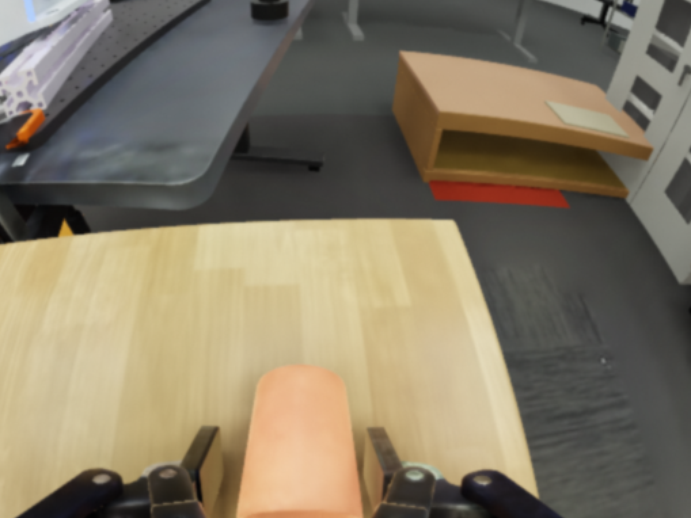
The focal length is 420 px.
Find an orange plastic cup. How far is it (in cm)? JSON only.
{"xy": [284, 450], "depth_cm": 12.2}
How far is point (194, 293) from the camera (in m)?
0.204
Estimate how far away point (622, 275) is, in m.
1.191
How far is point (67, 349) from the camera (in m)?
0.185
